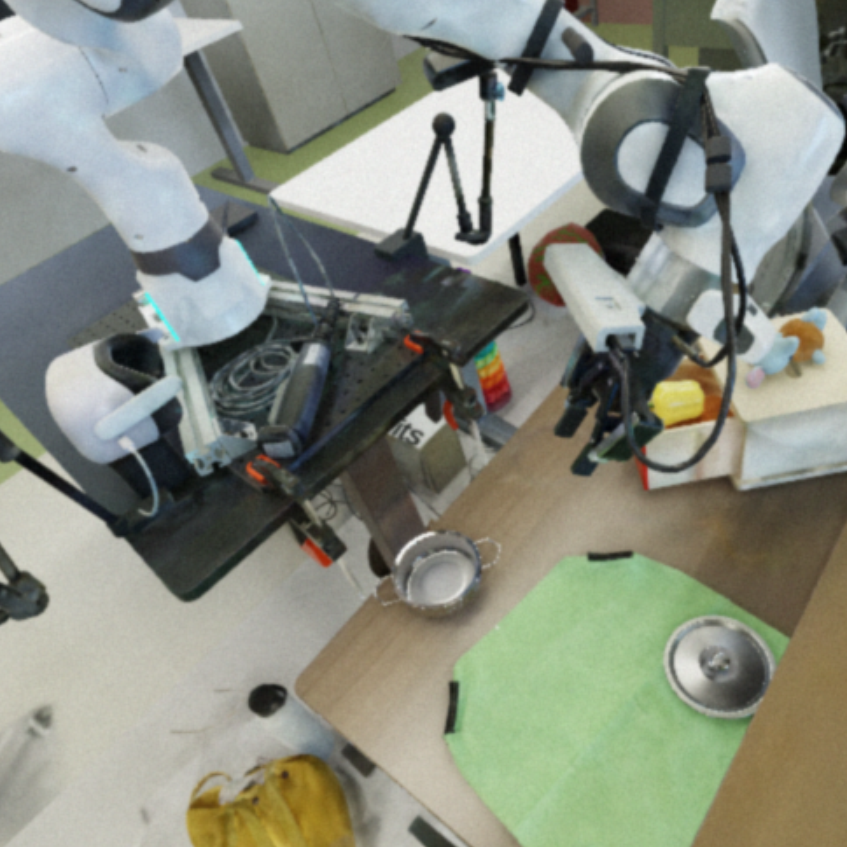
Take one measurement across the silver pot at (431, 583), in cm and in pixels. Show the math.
Actual span ≈ 9.9 cm
Opposite edges: (402, 548), (473, 596)
Span in pixels = √((473 − 402)² + (596 − 548)²) = 86 px
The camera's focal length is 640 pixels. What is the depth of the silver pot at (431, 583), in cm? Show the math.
Depth = focal length × actual span ÷ span in pixels = 640 × 9.9 ÷ 86 = 73.7 cm
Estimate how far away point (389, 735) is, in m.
0.61
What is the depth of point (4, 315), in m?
1.22
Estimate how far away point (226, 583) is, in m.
1.66
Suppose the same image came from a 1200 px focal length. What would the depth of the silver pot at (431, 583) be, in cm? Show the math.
Depth = focal length × actual span ÷ span in pixels = 1200 × 9.9 ÷ 86 = 138.1 cm
